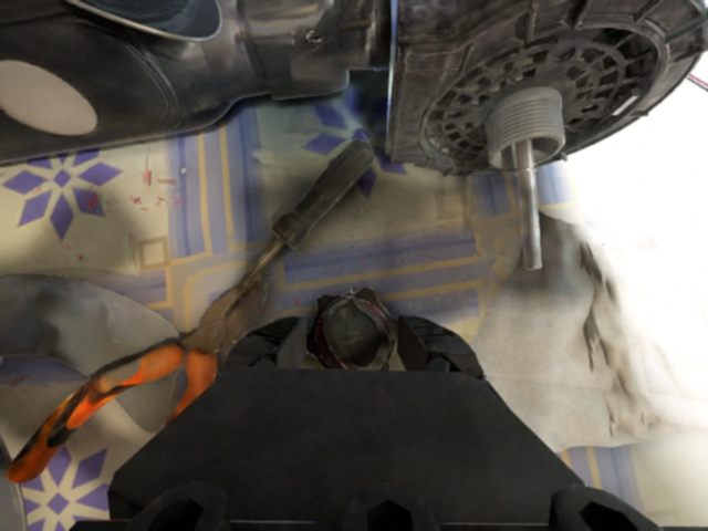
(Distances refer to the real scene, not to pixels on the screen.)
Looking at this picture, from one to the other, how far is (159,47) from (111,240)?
0.144 metres

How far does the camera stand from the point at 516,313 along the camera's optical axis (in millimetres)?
202

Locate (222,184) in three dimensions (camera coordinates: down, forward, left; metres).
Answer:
(-0.064, 0.224, 0.103)

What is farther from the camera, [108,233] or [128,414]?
[108,233]

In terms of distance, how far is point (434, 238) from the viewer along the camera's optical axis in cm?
21.9

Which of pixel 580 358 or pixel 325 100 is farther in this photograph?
pixel 325 100

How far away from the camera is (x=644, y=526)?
15 mm

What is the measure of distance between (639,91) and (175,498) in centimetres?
22.2

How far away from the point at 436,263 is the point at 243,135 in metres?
0.183

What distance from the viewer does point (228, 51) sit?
0.541 ft

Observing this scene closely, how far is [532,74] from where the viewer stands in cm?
13.8

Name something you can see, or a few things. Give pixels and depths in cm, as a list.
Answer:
- dark grey screwdriver (350, 168): 20.4 cm
- orange handled pliers (97, 391): 17.8 cm

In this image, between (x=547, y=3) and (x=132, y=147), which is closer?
(x=547, y=3)

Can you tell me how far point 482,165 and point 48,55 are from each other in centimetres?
26.5

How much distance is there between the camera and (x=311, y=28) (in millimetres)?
161

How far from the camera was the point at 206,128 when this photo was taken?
22.9 cm

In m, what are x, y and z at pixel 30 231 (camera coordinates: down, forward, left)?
(-0.026, 0.220, 0.249)

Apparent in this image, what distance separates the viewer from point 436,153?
196mm
